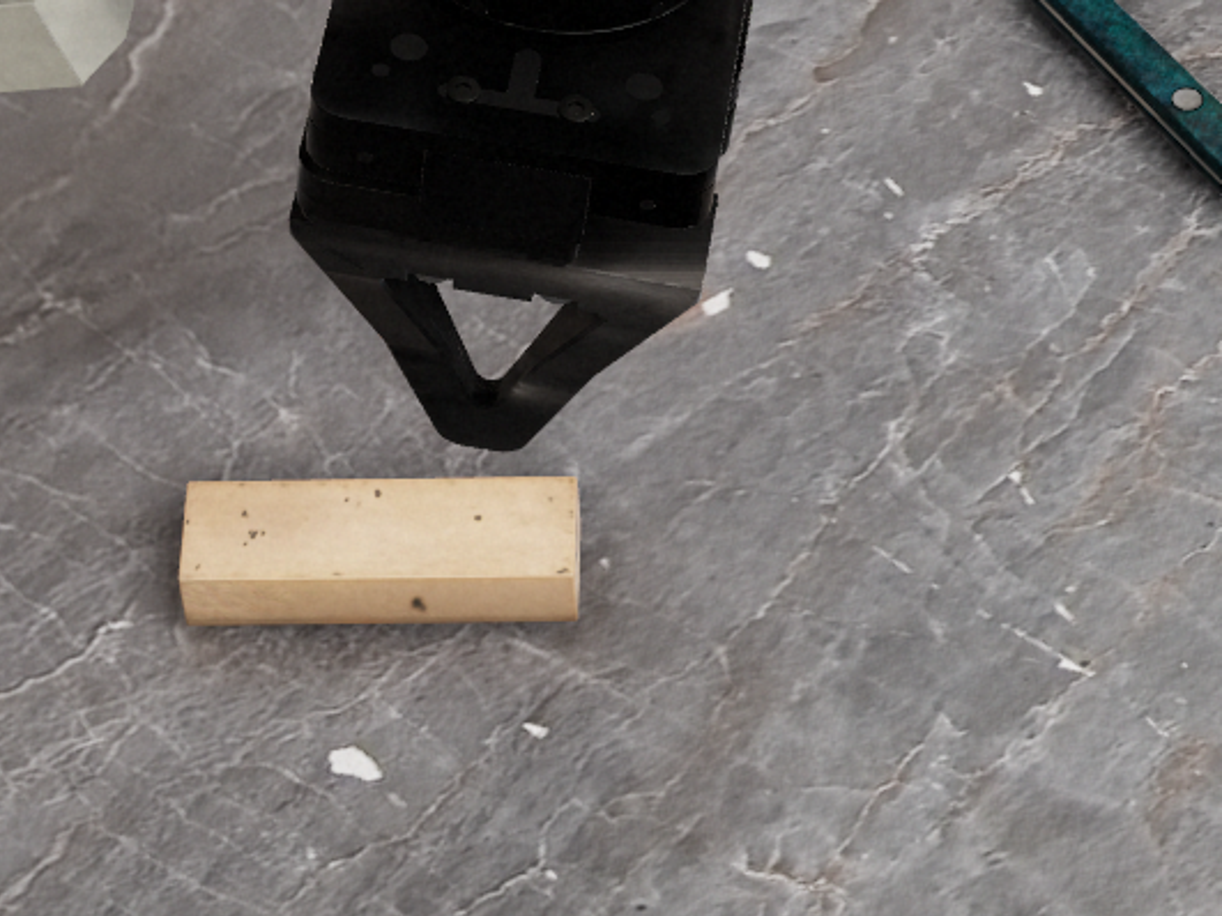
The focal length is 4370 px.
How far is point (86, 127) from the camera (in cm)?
91.9
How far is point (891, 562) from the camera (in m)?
0.83
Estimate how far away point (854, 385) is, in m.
0.86
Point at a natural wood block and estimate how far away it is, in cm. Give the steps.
Pixel: (422, 571)
Opposite edges: (182, 553), (579, 549)
Size in the image = sqrt((579 - 182)^2 + (553 - 549)^2) = 397 px
Physical size ≈ 7.5 cm
Distance from the camera = focal length * physical size / size in the image = 4370 * 7.5 / 397 = 82.6 cm
